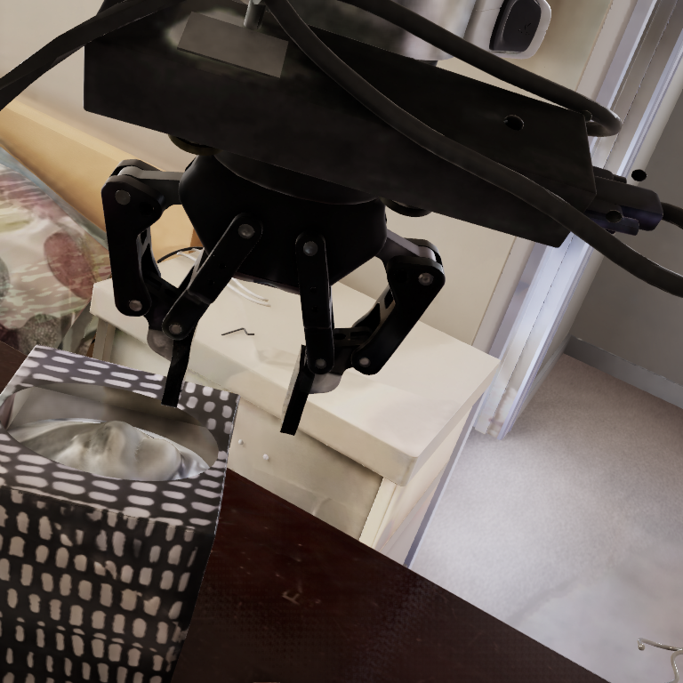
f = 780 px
[INFO] lens-to-spot at pixel (614, 31) distance: 42.6 inches.
[INFO] distance camera to the spot at pixel (11, 600): 13.7 inches.
[INFO] est. distance the spot at pixel (614, 31) to the spot at pixel (321, 339): 37.2 inches.
[INFO] the spot at pixel (557, 557) depth estimate: 75.5 inches.
[INFO] nearer item, the spot at pixel (139, 195) vs the spot at pixel (54, 400): The spot at pixel (139, 195).
